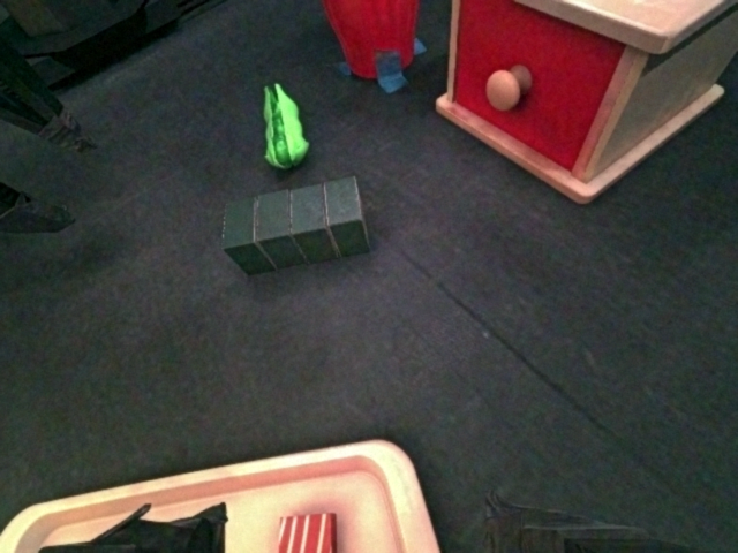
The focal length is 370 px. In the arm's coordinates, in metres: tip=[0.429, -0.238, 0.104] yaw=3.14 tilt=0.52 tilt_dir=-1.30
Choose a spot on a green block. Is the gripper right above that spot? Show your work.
Green block: pixel (236, 244)
Spot straight below the gripper: (398, 503)
Offset right in the image ~ -0.093 m
Offset up in the image ~ 0.137 m
Image right, in the arm's axes = (cos(yaw), sin(yaw)) = (cos(3.14), sin(3.14)) = (-1.000, 0.002)
Image up, in the arm's axes = (-sin(yaw), cos(yaw)) = (-0.002, -1.000)
Move = offset right * image right + offset up * image up = -0.093 * (-1.000, 0.002) + 0.137 * (-0.002, -1.000) = (0.093, -0.137) m
New position = tip + move = (0.429, -0.238) + (0.093, -0.137) = (0.522, -0.375) m
Length of the move = sqrt(0.093**2 + (-0.137)**2) = 0.166 m
Lined up (within 0.02 m)? 0.166 >= 0.02, so no
